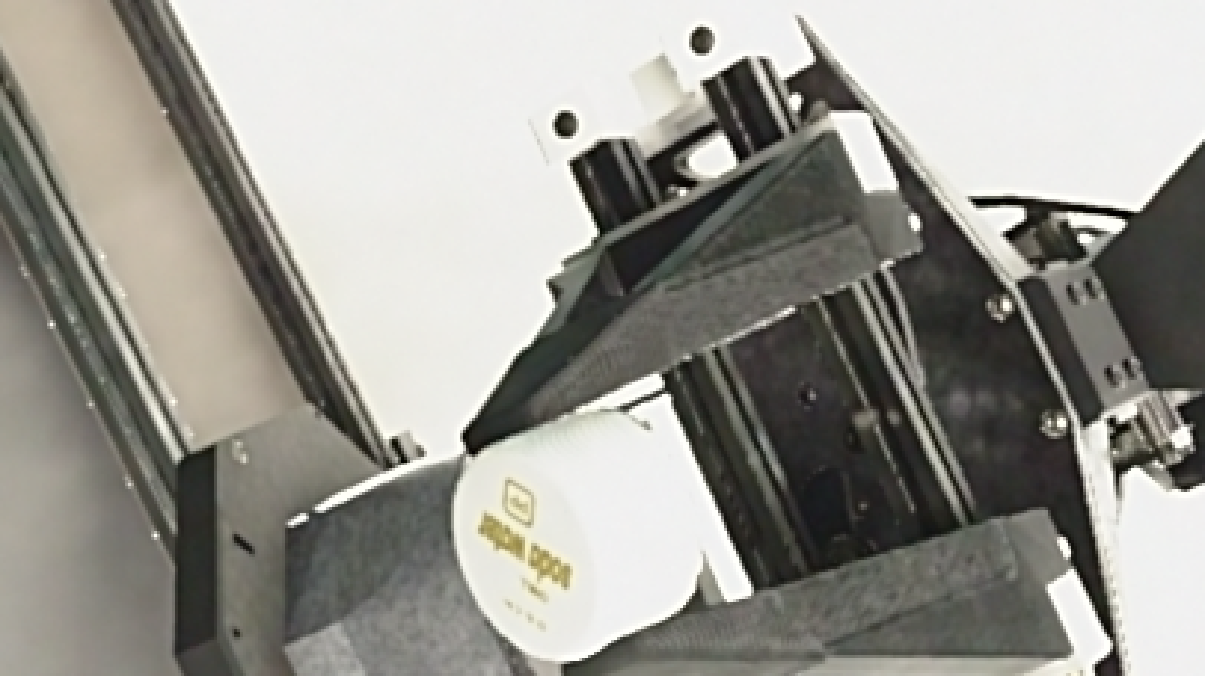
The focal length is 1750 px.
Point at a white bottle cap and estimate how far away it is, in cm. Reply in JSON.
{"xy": [618, 523], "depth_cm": 22.0}
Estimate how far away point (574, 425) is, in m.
0.23
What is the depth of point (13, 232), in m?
0.64
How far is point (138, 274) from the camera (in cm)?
71.3
